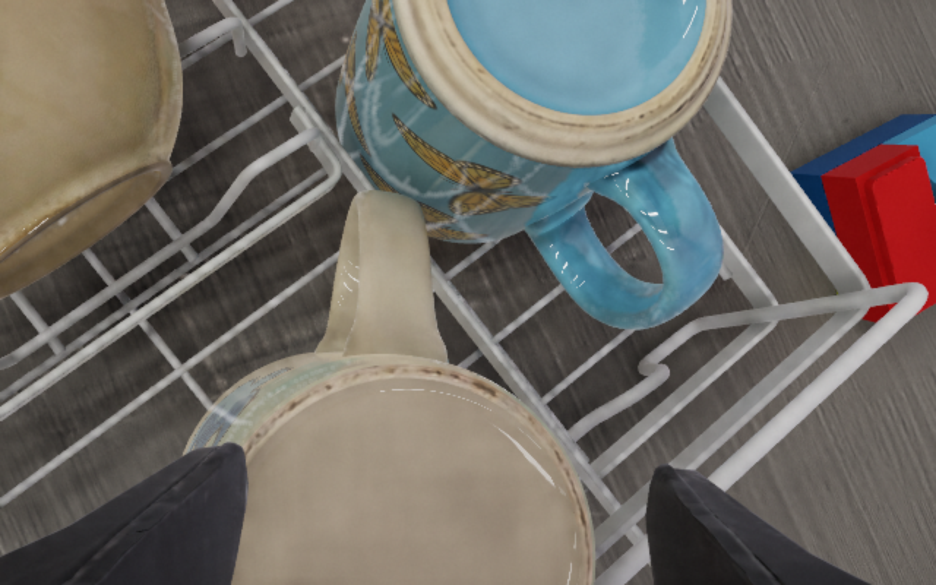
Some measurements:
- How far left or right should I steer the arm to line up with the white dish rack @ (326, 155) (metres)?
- I'd say 0.041 m left.
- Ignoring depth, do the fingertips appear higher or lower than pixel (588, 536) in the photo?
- In the photo, the fingertips appear higher than pixel (588, 536).
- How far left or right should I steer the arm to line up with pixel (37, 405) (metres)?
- I'd say 0.145 m left.
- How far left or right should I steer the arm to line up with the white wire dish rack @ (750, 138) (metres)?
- I'd say 0.085 m right.
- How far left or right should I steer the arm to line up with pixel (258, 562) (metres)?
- I'd say 0.034 m left.
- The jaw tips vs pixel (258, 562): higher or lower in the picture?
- In the picture, the jaw tips appear higher than pixel (258, 562).
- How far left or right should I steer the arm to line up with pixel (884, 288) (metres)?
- I'd say 0.119 m right.
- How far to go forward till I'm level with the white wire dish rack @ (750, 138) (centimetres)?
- Approx. 16.0 cm.
